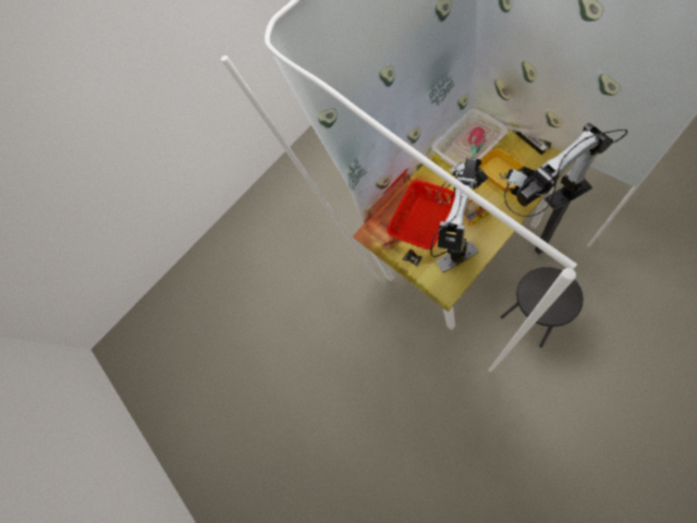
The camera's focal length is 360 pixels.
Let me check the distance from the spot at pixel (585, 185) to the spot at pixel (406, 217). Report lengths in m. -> approx. 0.87 meters
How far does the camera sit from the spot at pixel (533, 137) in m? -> approx. 1.78 meters
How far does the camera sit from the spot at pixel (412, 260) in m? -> approx. 1.77 meters
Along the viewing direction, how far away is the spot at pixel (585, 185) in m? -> approx. 1.65 meters
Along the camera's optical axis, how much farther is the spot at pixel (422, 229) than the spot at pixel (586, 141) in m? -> approx. 0.55 meters
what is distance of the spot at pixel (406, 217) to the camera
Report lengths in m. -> approx. 1.86 meters
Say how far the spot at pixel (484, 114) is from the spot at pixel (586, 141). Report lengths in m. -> approx. 0.68 meters
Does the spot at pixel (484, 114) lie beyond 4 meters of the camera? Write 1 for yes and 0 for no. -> 0
